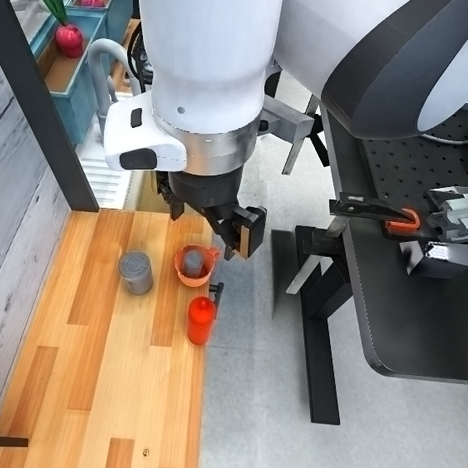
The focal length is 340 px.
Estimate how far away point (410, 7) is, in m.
0.163
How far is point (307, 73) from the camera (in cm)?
22.0
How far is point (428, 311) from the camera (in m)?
0.369
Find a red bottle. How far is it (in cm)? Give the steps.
Location: (202, 319)
Opposite edges: (187, 320), (213, 321)
Apparent span = √((213 - 187)² + (321 - 320)²) = 26 px
Real span ≈ 3.1 cm
Depth = focal length · real span / apparent span = 340 · 3.1 / 26 = 40.5 cm
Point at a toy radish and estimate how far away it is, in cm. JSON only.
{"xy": [75, 41], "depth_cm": 61.0}
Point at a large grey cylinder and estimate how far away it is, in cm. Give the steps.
Location: (138, 266)
Opposite edges: (121, 276), (152, 270)
Apparent span = √((152 - 121)² + (276 - 270)²) = 32 px
Real span ≈ 4.2 cm
Depth = focal length · real span / apparent span = 340 · 4.2 / 32 = 44.6 cm
